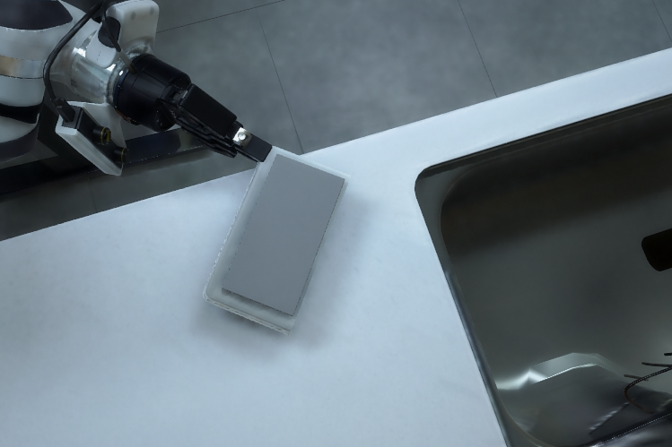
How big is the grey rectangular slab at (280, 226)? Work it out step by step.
Real size ≈ 17.5 cm
Edge pixels: (244, 317), (307, 159)
Apparent size = sqrt((307 - 244)^2 + (317 - 159)^2) = 170 px
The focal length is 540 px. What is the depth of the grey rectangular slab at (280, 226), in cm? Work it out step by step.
Distance from the camera = focal length * real size / apparent size = 540 * 17.5 / 170 = 55.6 cm
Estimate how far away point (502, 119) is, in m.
0.650
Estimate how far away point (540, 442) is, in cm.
60.2
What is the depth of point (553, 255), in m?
0.841
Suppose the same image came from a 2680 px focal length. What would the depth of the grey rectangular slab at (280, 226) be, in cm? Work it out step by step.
Distance from the camera = focal length * real size / apparent size = 2680 * 17.5 / 170 = 275.9 cm
